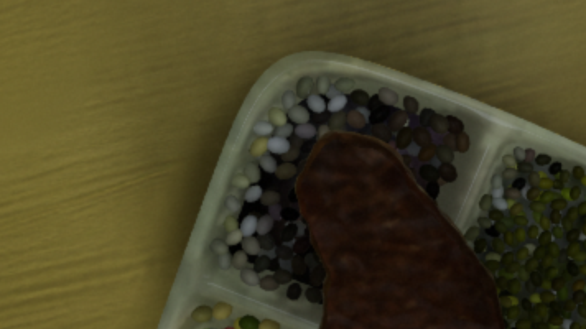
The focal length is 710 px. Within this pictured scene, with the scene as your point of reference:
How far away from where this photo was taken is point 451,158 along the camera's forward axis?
22.2 centimetres

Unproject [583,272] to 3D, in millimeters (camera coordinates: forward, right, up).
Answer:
(221, 96, -36)

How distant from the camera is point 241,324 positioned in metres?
0.249

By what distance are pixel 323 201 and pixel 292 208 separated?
0.028 metres

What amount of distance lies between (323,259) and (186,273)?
5.1 cm

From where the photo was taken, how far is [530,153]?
0.219 meters

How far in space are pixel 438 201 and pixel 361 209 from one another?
3.5 cm

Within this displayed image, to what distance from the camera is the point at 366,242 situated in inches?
8.35

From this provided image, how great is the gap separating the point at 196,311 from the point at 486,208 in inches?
4.14

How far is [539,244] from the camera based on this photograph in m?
0.227

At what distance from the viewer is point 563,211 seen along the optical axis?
0.736 feet

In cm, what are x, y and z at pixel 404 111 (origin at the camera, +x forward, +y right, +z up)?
(22.4, 3.5, 1.7)

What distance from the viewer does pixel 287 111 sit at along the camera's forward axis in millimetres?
237

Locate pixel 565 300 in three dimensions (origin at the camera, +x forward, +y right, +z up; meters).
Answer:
(0.229, 0.093, -0.046)

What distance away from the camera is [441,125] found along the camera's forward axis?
8.65 inches

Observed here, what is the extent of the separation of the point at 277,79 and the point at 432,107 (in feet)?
0.161

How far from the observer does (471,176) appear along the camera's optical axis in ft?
0.724
